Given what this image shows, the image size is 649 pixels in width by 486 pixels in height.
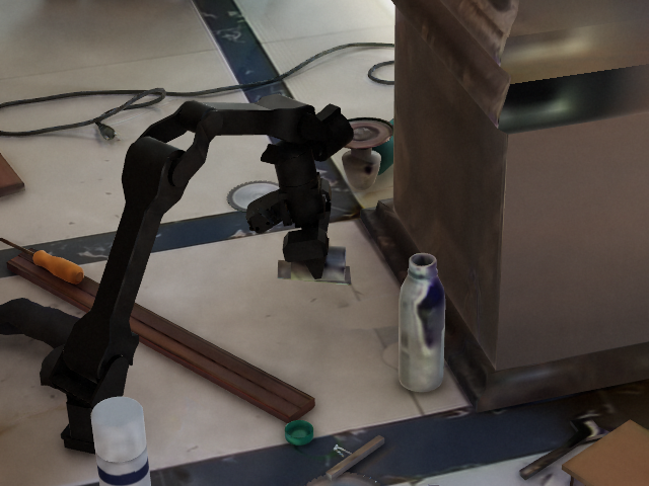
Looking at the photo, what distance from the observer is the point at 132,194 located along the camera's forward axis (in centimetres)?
188.1

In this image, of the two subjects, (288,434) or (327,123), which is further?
(327,123)

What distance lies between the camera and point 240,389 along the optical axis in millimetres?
2033

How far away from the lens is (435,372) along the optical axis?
2025mm

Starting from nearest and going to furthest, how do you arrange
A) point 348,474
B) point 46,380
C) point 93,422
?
1. point 93,422
2. point 348,474
3. point 46,380

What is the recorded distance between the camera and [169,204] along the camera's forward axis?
1.885m

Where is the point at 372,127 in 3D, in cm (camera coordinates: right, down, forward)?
(8.1, -19.5, 249.7)

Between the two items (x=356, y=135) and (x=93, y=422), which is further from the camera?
(x=356, y=135)

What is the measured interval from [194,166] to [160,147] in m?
0.049

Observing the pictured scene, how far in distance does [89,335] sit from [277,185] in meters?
0.706

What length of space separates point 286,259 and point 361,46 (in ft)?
3.290

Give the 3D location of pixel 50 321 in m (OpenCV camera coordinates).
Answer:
(-0.387, 0.111, 2.095)

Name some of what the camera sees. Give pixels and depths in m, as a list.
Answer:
- reddish brown wooden plank [246, 383]: 2.044 m
- black power cord [106, 130]: 2.672 m
- spanner [586, 428]: 1.959 m
- orange handled screwdriver [65, 271]: 2.246 m
- bottle [419, 370]: 2.017 m

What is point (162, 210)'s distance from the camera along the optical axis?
1.888 m

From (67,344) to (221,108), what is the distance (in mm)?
363

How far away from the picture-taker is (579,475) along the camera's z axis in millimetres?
1832

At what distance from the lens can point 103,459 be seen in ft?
5.407

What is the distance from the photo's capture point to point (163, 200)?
1872mm
